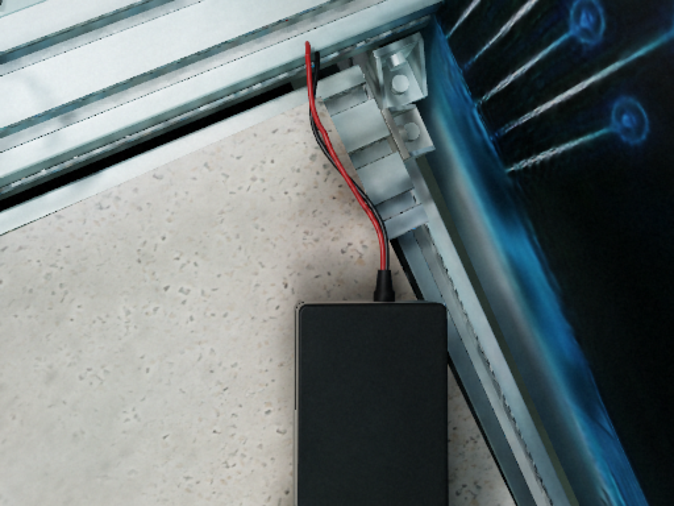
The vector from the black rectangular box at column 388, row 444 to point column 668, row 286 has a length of 0.12 metres.
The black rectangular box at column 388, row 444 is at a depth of 0.23 metres.
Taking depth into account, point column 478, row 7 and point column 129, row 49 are 0.15 metres apart.
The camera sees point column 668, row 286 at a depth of 0.20 metres.
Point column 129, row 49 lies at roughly 0.24 metres from the camera.
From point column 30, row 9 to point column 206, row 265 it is 0.13 metres.
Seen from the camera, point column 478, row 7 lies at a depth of 0.24 metres.
